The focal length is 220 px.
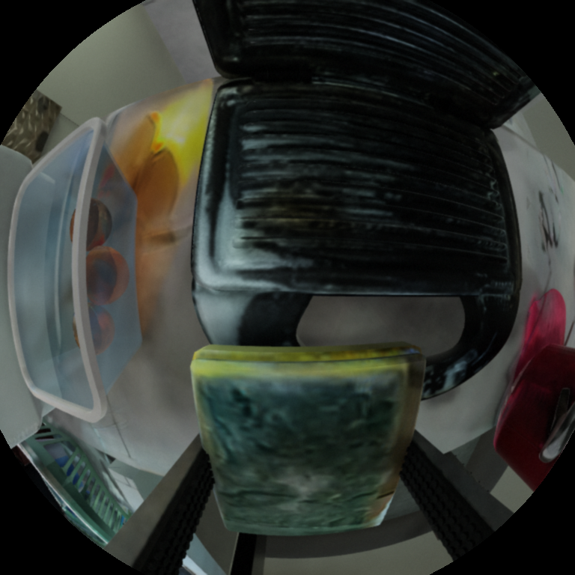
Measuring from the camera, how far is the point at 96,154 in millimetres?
66

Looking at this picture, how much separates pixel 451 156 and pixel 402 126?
1.50 inches

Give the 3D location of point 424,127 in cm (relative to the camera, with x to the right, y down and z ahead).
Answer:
(8.6, -10.1, 9.4)

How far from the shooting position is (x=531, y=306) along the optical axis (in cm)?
14.0

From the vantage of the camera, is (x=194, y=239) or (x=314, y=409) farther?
(x=194, y=239)

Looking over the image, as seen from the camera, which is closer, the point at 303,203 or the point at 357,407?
the point at 357,407

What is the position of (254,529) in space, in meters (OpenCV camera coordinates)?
(-0.017, 0.120, 0.061)

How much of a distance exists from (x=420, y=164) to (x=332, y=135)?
0.054 meters

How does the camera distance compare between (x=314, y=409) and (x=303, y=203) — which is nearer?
(x=314, y=409)

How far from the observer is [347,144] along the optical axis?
0.095 meters

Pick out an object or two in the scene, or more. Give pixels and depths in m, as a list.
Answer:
- clear plastic tub (93,293): 0.083 m

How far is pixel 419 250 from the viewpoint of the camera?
3.70 inches

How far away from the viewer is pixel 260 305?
0.320ft

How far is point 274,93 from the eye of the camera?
0.314 feet

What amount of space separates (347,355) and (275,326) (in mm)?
37

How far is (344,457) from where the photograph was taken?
0.206 ft

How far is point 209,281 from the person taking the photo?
96mm

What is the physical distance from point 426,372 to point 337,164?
0.397 feet
